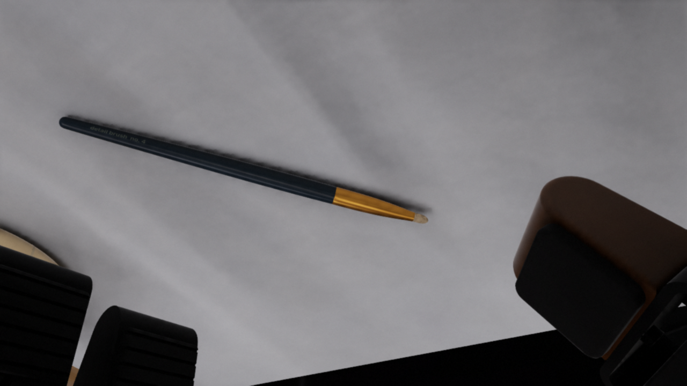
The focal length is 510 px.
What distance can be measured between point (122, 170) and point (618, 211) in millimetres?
187

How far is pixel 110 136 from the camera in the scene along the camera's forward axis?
194 millimetres

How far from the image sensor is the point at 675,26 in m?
0.147

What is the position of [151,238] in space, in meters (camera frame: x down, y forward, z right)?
(0.022, 0.248, -0.093)

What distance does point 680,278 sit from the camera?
82 millimetres

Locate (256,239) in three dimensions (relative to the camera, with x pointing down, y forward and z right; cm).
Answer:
(2.2, 24.0, -4.1)

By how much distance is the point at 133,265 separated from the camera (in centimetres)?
26.6

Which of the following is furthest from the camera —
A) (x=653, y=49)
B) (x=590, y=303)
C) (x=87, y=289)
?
(x=653, y=49)

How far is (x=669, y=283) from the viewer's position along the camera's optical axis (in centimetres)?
8.3

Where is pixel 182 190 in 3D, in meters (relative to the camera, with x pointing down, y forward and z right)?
(-0.001, 0.220, -0.069)

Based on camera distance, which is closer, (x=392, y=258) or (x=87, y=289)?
(x=87, y=289)

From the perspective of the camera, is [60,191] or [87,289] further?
[60,191]

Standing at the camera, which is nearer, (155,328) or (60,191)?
(155,328)

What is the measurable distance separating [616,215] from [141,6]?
5.72 inches

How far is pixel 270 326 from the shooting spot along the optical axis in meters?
0.299

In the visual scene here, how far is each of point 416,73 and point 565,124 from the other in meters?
0.055

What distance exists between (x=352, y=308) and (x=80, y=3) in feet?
0.620

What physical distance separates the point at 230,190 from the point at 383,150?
6.9 cm

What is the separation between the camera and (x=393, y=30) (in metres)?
0.157

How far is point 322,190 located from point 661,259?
0.130m

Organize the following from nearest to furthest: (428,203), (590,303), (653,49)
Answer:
1. (590,303)
2. (653,49)
3. (428,203)

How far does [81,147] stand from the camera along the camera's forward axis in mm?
207

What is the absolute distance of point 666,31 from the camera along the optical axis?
0.148 m
